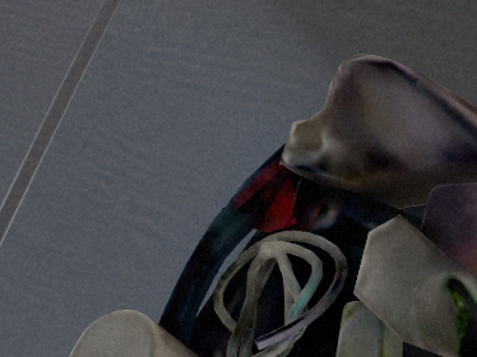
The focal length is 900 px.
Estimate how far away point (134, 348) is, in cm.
31.8
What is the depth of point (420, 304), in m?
0.275
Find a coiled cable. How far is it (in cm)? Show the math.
Pixel: (263, 263)
Edge pixels: (228, 344), (322, 237)
Span in pixels = √((322 - 228)² + (344 - 237)²) = 142 px
Actual span ≈ 5.5 cm
Depth = focal length × actual span / span in pixels = 900 × 5.5 / 142 = 34.9 cm
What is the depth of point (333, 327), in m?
0.332
